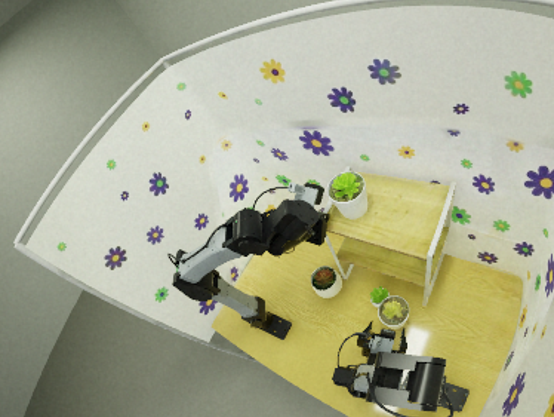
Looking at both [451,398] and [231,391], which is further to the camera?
[231,391]

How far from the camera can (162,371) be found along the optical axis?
1867 millimetres

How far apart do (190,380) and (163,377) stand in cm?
27.1

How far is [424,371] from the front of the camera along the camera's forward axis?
37.7cm

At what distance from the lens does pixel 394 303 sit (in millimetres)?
757

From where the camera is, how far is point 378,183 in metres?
0.73

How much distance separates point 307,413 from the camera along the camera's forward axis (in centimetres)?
133.8

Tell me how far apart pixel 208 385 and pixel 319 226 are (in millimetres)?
1632

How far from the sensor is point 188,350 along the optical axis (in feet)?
6.21

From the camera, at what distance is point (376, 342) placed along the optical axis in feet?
2.12

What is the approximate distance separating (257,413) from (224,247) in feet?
4.71

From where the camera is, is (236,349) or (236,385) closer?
(236,385)

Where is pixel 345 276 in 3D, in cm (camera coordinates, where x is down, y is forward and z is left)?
(23.3, 97.3, -23.8)

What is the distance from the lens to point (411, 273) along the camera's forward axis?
0.73 meters

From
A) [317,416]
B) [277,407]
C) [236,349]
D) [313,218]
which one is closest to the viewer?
[313,218]

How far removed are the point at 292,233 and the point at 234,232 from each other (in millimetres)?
110

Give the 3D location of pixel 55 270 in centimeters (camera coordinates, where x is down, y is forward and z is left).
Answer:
(16.7, 64.0, 61.6)
